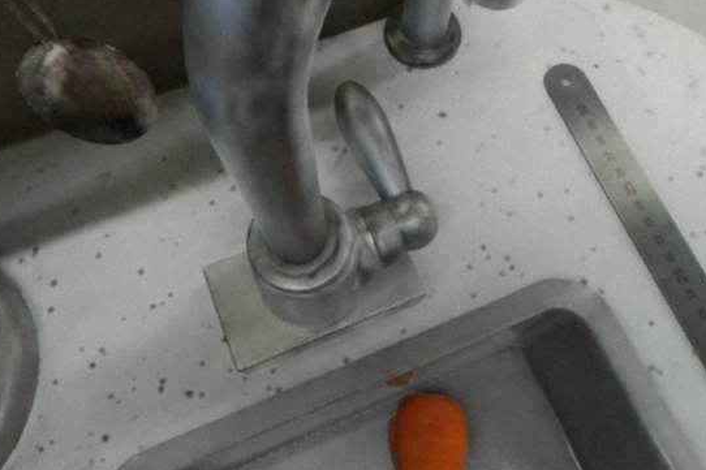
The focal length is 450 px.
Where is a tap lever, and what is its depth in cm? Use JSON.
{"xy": [403, 208], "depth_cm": 17.3}
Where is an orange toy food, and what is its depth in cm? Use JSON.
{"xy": [421, 452], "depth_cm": 24.5}
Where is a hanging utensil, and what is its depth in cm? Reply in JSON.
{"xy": [64, 68], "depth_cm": 14.4}
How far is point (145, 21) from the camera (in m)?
0.20
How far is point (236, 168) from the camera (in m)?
0.08
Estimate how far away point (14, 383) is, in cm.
19.6
